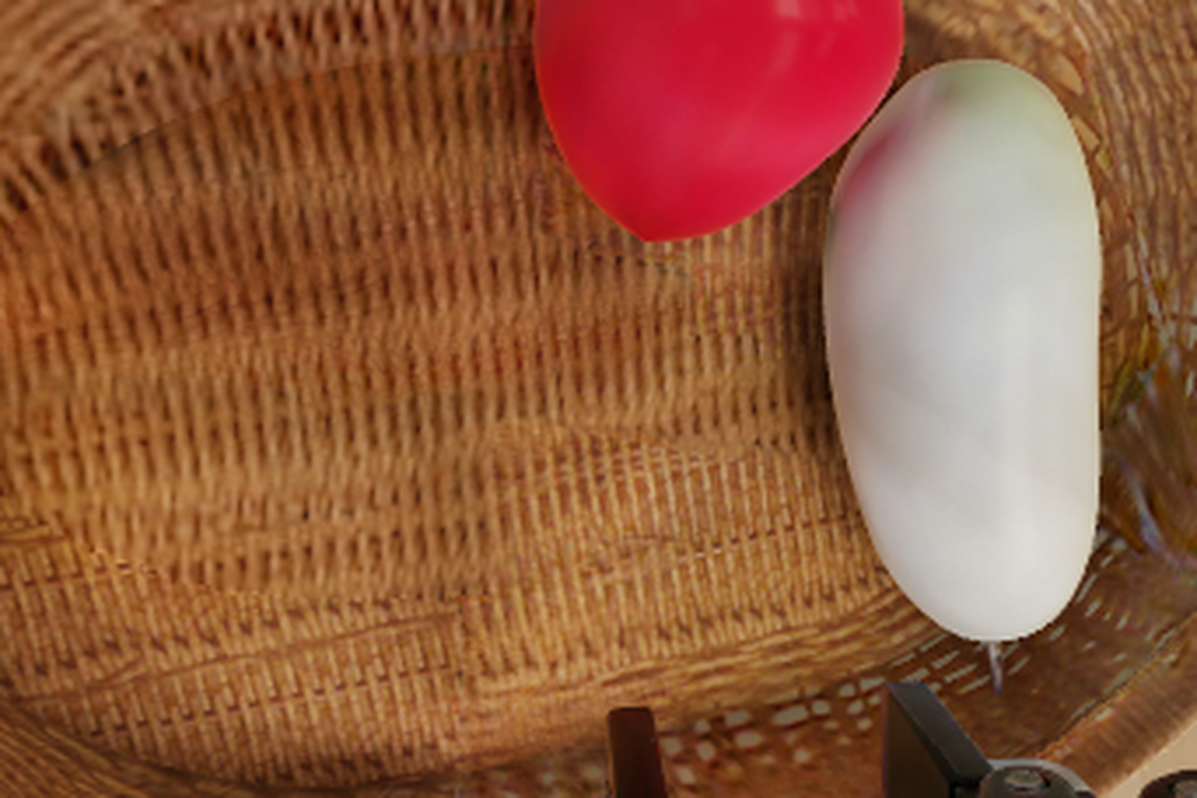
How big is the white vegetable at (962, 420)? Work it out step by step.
Actual span: about 13.0 cm
Opposite edges: (962, 59), (962, 637)
Apparent span = 637 - 59 = 578 px
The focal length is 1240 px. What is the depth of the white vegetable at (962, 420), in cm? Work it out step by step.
Depth = focal length * actual span / apparent span = 1240 * 13.0 / 578 = 27.9 cm
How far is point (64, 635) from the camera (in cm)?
28.9
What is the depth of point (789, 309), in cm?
31.5
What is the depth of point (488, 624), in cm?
31.2
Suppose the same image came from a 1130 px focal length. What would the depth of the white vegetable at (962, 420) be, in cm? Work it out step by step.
Depth = focal length * actual span / apparent span = 1130 * 13.0 / 578 = 25.4 cm
